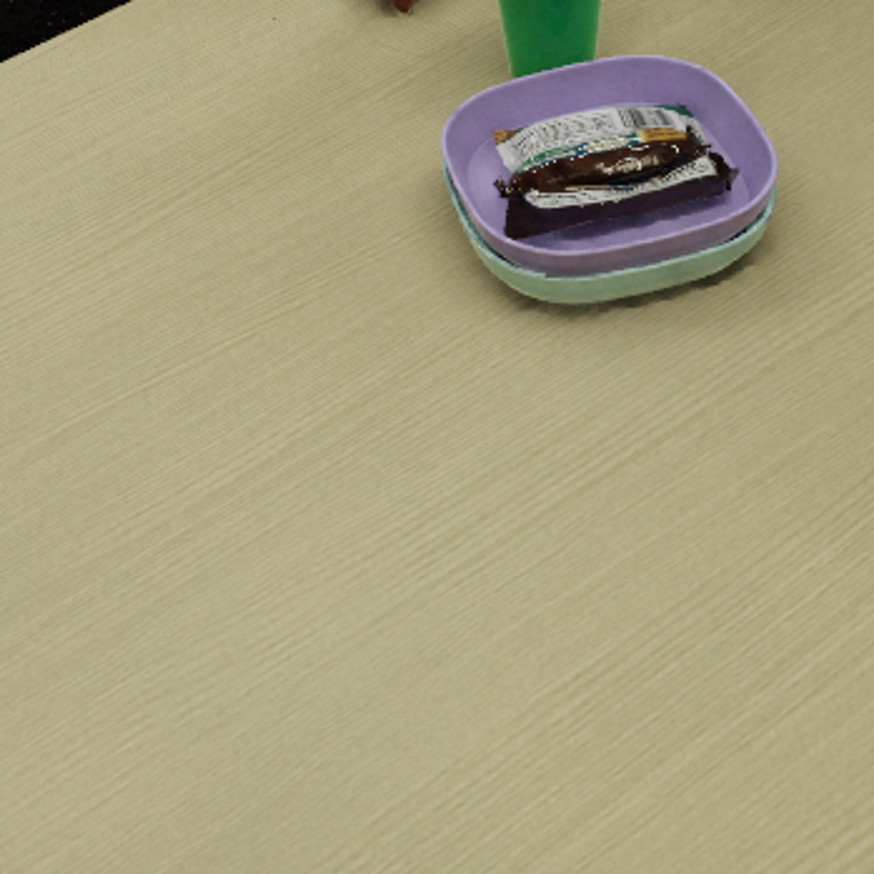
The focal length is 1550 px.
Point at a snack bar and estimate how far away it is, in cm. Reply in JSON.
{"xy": [537, 214], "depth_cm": 91.3}
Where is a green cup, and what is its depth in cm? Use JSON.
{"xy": [544, 18], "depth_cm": 102.9}
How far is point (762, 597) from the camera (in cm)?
74.1
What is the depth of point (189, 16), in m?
1.24
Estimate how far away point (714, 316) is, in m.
0.89
